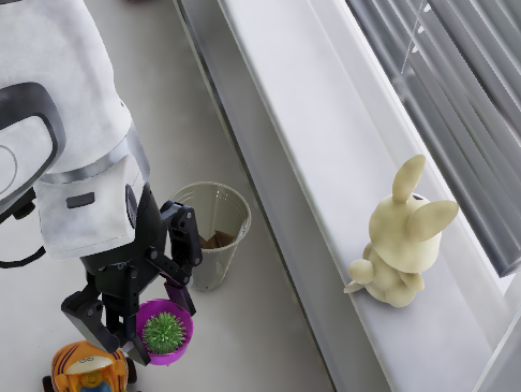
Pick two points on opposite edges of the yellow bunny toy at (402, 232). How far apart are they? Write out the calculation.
Physical span: about 5.7 cm
Edges: (369, 217), (438, 248)
Apparent span = sqrt((438 - 369)^2 + (248 - 217)^2) = 76 px
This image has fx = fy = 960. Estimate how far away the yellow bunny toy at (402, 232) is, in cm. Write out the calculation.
Distance = focal length * physical span / apparent span = 960 * 5.7 / 76 = 72.0 cm
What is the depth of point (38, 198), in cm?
69.1
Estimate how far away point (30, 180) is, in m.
0.63
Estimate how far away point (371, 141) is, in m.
0.88
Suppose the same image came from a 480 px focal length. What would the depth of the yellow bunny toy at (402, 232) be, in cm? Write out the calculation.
Distance = focal length * physical span / apparent span = 480 * 5.7 / 76 = 36.0 cm
